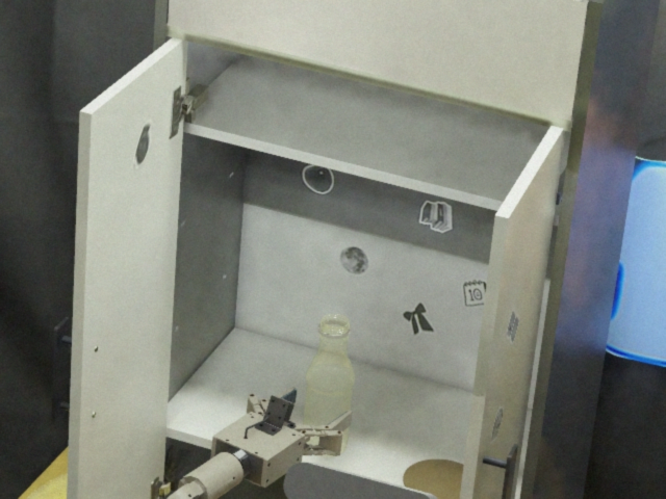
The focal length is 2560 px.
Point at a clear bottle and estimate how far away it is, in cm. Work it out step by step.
Location: (318, 410)
Edge pixels: (308, 368), (353, 372)
Size in pixels = sqrt((353 - 308)^2 + (372 - 368)^2) = 45 px
Real size: about 5.7 cm
Depth = focal length * real size / size in pixels = 2560 * 5.7 / 45 = 324.3 cm
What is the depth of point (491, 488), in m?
2.932
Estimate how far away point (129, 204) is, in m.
2.958
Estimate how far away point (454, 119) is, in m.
3.135
